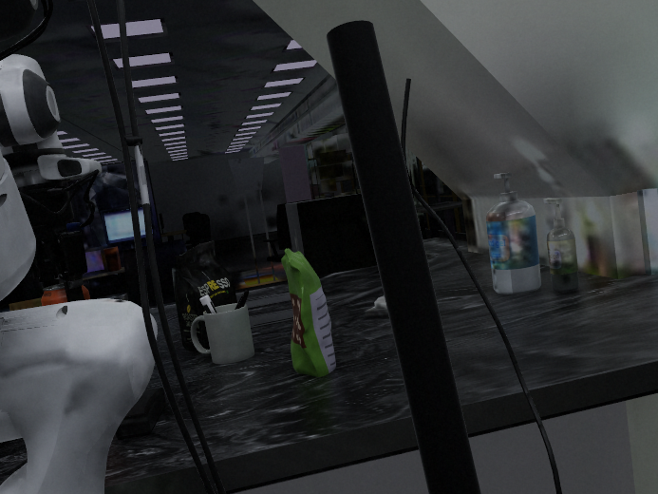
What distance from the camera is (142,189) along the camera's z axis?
46.2 centimetres

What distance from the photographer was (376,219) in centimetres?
39.7

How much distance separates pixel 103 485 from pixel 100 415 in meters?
0.087

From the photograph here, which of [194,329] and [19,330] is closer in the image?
[19,330]

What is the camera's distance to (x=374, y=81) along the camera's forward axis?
40.0 cm

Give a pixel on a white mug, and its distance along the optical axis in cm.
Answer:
(226,342), 118.1 cm

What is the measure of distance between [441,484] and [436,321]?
9.6 centimetres

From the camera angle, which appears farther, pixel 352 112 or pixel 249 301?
pixel 249 301

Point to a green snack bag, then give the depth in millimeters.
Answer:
(302, 292), 994 millimeters

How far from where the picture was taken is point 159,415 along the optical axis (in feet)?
3.107

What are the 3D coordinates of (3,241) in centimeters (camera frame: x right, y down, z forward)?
(-23.7, -0.4, 47.6)

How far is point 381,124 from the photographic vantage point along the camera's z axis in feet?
1.303

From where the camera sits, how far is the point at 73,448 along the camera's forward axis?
550 mm

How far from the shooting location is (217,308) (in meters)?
1.247

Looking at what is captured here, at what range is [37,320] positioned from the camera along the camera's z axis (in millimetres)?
556

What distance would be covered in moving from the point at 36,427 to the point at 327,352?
551 millimetres

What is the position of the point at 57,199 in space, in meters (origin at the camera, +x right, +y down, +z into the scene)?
(-0.383, -0.068, 0.924)

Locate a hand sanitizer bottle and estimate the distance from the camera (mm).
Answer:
(506, 232), 1370 mm

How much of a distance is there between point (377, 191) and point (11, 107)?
602 millimetres

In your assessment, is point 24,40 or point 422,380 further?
point 24,40
